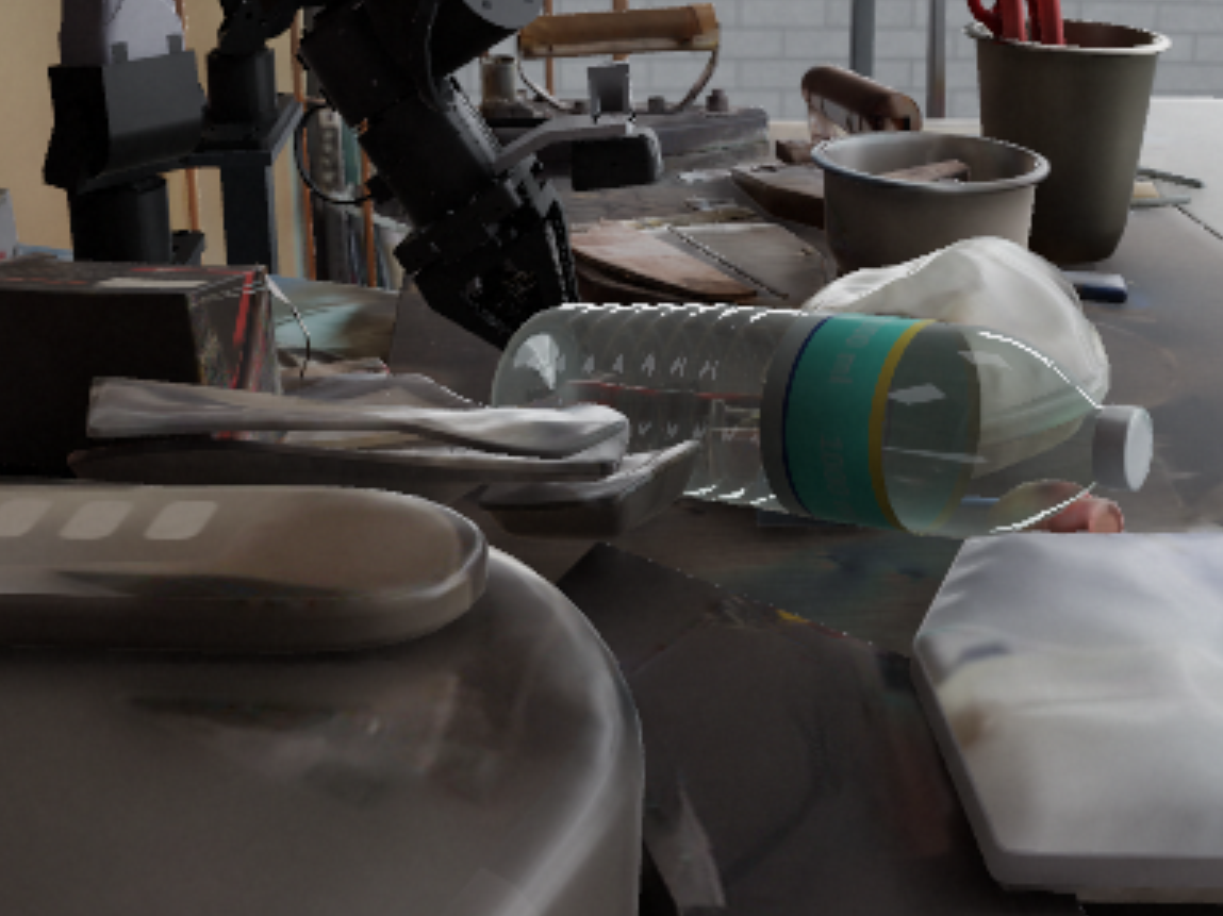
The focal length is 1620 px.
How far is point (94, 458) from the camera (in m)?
0.535
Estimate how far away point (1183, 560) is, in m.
0.537
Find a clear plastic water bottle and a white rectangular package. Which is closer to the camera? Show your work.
Clear plastic water bottle: pixel (1007, 403), depth ≈ 54.3 cm
White rectangular package: pixel (1071, 742), depth ≈ 43.5 cm
Compare the depths: 43.5 < 54.3
Answer: white rectangular package
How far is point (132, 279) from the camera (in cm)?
62.2
